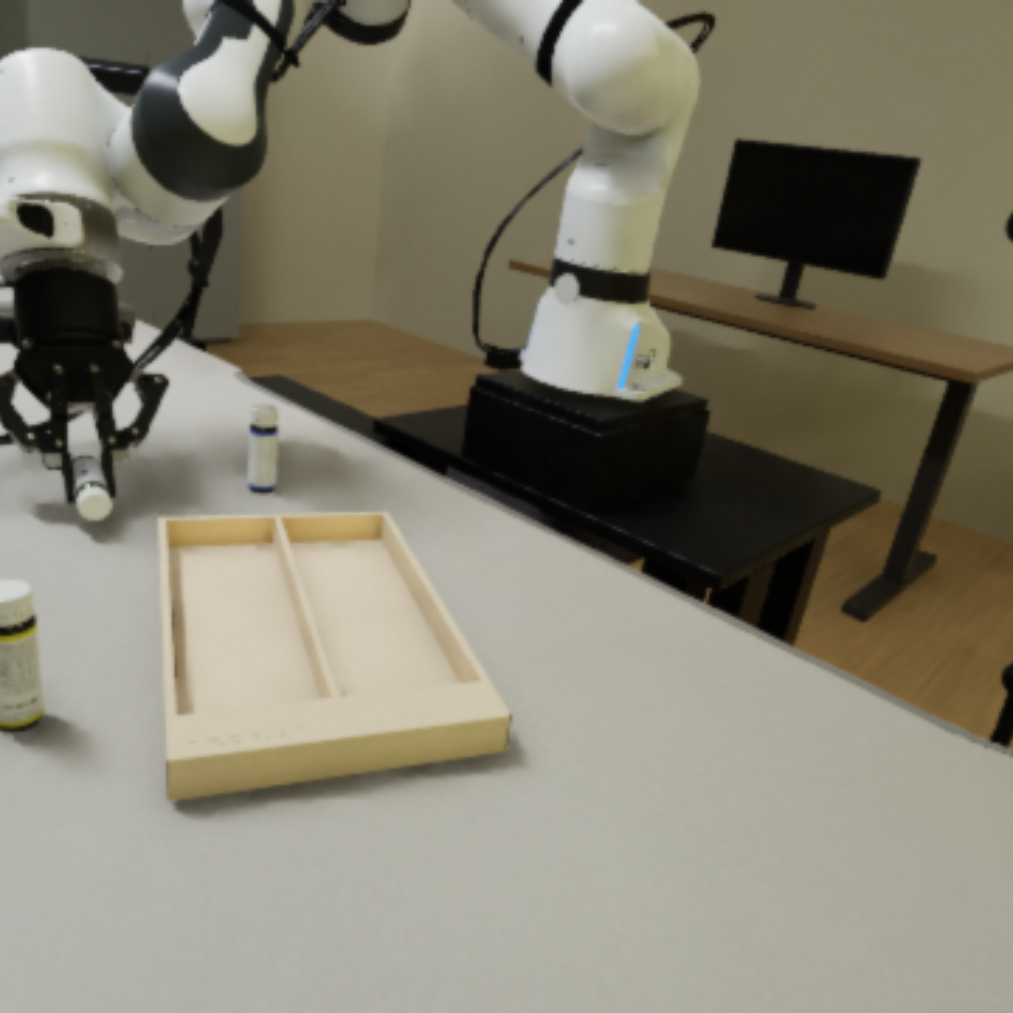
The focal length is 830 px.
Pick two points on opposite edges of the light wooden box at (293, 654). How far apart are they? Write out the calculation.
Actual size ≈ 17.7 cm
Opposite edges: (163, 659), (469, 648)
Size in the image = √((469 − 163)² + (659 − 648)²) = 306 px
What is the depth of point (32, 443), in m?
0.63
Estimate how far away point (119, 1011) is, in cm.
30.6
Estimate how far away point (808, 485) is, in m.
1.17
